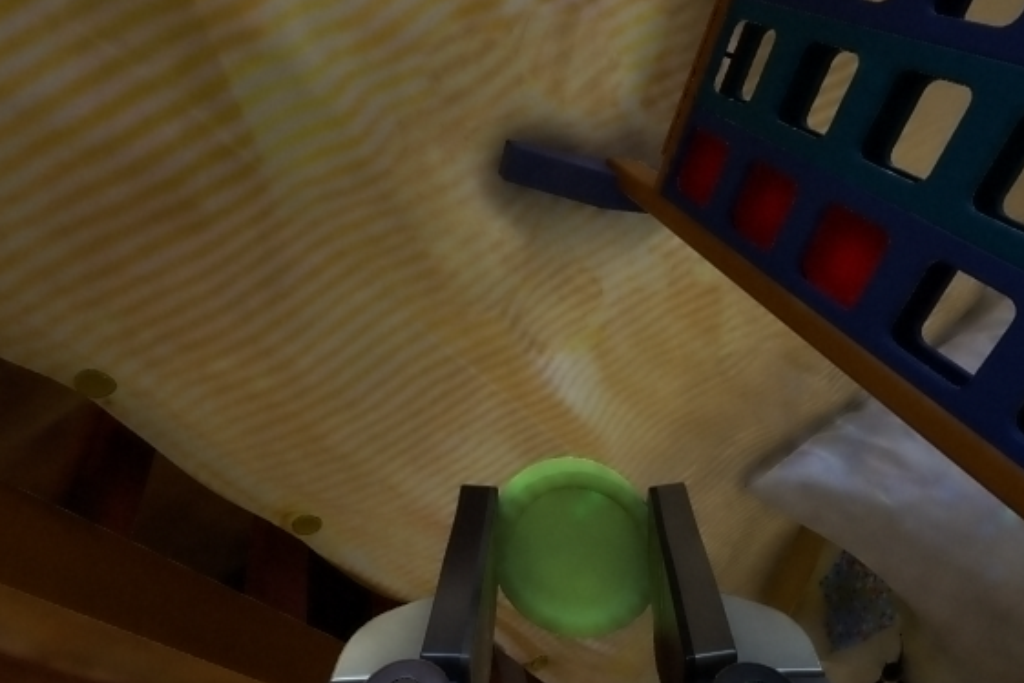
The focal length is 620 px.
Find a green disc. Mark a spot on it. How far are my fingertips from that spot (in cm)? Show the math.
Where the fingertips would meet: at (572, 520), depth: about 11.9 cm
Green disc: at (555, 561), depth: about 11.6 cm
Ahead = object depth - fingertip depth = 11.6 - 11.9 = -0.3 cm
Right of the fingertips: about -0.3 cm
Down from the fingertips: about 0.6 cm
Total distance = sqrt(ahead^2 + right^2 + down^2) = sqrt((-0.3)^2 + (-0.3)^2 + 0.6^2) = 0.7 cm
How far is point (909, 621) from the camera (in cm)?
56.7
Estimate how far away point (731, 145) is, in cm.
19.5
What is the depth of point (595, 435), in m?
0.329
